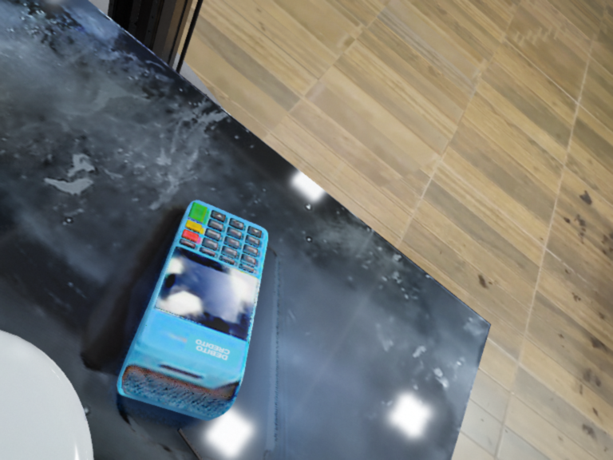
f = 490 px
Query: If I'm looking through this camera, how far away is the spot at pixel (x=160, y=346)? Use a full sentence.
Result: The camera sees the spot at pixel (x=160, y=346) at a depth of 30.5 cm.
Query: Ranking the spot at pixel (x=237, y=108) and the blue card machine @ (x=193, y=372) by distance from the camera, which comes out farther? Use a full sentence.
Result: Out of the spot at pixel (x=237, y=108) and the blue card machine @ (x=193, y=372), the one further from the camera is the spot at pixel (x=237, y=108).
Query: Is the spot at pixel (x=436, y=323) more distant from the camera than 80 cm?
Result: no
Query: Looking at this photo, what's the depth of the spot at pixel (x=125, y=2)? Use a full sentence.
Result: From the lens, the spot at pixel (x=125, y=2) is about 106.6 cm away.
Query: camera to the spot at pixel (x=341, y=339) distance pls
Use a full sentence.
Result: The distance between the lens and the spot at pixel (x=341, y=339) is 43.6 cm.
